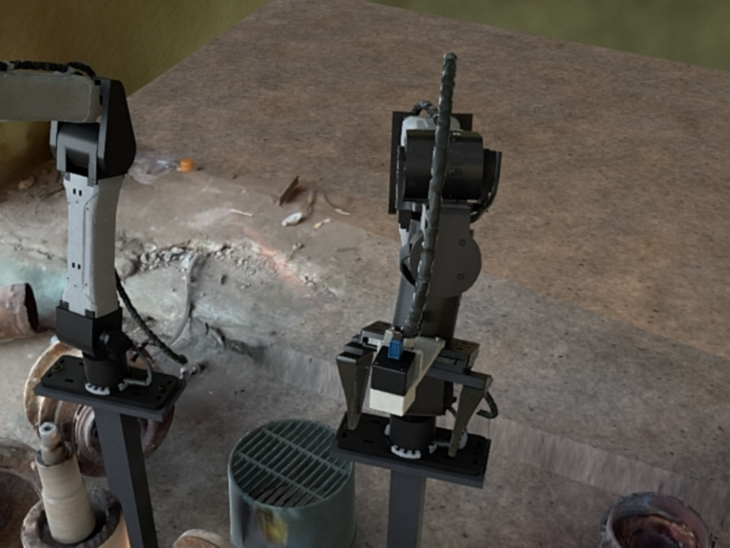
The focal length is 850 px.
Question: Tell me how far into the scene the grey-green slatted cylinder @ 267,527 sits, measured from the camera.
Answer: 138.2 cm or so.

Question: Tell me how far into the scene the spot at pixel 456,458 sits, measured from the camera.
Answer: 114.3 cm or so.

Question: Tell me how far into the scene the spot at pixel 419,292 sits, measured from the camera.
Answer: 62.7 cm or so.

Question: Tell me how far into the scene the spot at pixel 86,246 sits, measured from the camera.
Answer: 111.9 cm or so.

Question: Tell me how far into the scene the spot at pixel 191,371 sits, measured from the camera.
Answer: 188.0 cm or so.

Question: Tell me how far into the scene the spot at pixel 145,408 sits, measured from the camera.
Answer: 122.3 cm or so.

